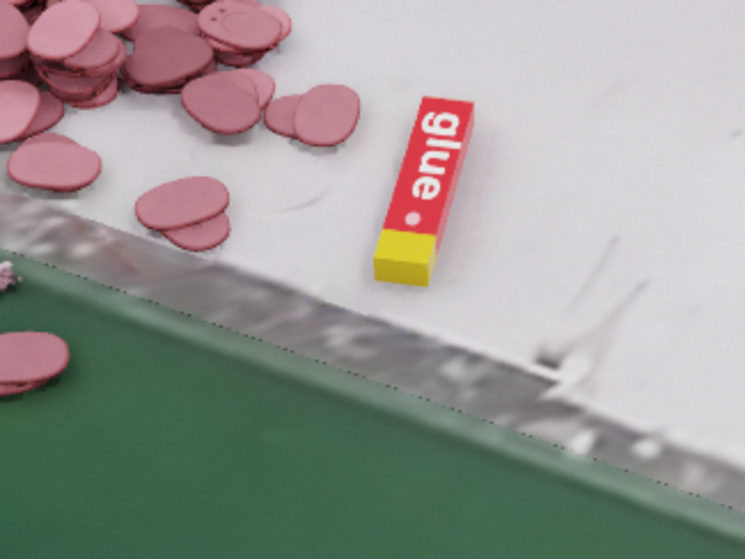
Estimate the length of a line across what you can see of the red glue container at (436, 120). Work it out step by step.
True span ≈ 2.2 cm
Edges: (396, 183), (453, 199)
Apparent span = √((453 - 396)² + (199 - 183)²) = 59 px
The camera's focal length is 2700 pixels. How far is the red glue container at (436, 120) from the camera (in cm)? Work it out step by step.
Depth = focal length × true span / apparent span = 2700 × 2.2 / 59 = 100.7 cm
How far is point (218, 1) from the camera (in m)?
1.065
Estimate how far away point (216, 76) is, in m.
1.027
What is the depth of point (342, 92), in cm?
102.4
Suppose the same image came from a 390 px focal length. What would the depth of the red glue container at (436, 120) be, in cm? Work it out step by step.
Depth = focal length × true span / apparent span = 390 × 2.2 / 59 = 14.5 cm
